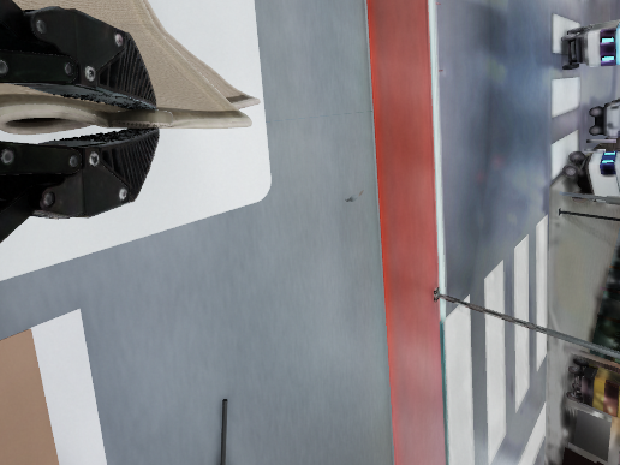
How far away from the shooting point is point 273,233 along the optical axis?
5.830 ft

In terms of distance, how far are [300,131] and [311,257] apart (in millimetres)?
678

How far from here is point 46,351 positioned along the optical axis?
3.818 ft

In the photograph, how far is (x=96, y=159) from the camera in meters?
0.12

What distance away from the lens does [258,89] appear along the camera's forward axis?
602 millimetres

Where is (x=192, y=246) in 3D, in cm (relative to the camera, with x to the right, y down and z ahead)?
(-50.1, 2.2, 146.4)

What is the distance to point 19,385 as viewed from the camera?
1.13m

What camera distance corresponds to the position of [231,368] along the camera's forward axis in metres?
1.76

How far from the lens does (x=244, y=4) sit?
539 millimetres

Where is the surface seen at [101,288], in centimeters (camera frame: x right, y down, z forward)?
(-73.4, 16.1, 123.9)

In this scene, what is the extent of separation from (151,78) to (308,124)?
5.382 feet

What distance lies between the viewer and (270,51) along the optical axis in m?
1.52

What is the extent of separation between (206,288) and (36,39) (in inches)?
60.81

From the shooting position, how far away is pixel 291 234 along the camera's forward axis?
6.137 feet

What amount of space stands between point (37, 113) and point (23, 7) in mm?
196

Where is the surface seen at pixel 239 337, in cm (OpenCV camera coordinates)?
(-35.5, 41.6, 175.5)
